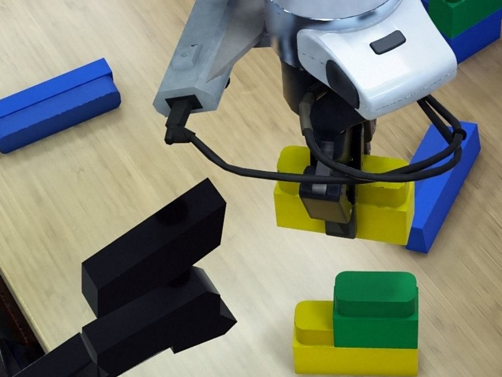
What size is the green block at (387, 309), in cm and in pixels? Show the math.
Real span: about 6.3 cm
Edge pixels: (333, 309), (418, 310)
Span in the image = sqrt((418 - 333)^2 + (310 - 309)^2) = 85 px
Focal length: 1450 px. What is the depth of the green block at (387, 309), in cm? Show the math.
Distance = focal length * real span / span in the image = 1450 * 6.3 / 85 = 107.5 cm
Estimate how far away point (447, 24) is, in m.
1.306
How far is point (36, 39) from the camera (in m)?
1.445
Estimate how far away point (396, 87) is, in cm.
84.4
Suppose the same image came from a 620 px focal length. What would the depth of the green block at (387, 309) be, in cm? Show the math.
Distance = focal length * real span / span in the image = 620 * 6.3 / 85 = 46.0 cm
